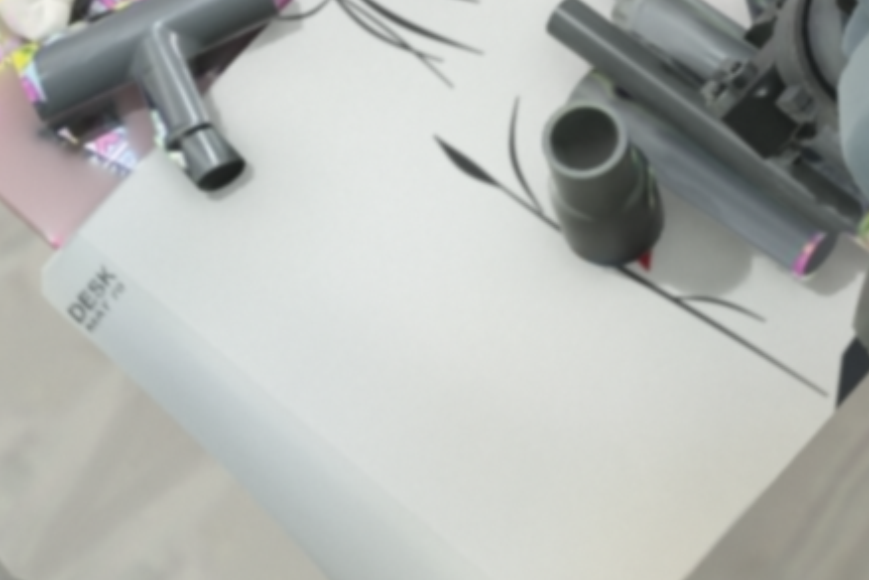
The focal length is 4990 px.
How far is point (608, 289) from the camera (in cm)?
203.1
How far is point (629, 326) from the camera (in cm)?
202.3
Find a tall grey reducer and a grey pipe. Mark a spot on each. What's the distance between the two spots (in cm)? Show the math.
Tall grey reducer: pixel (592, 205), depth: about 198.5 cm
Grey pipe: pixel (602, 46), depth: about 202.7 cm
Gap in the image plane: about 6.5 cm
Depth gap = 202.7 - 198.5 = 4.2 cm
Distance = sqrt(gap in the image plane^2 + depth gap^2) = sqrt(6.5^2 + 4.2^2) = 7.7 cm
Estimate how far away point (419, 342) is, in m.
2.036
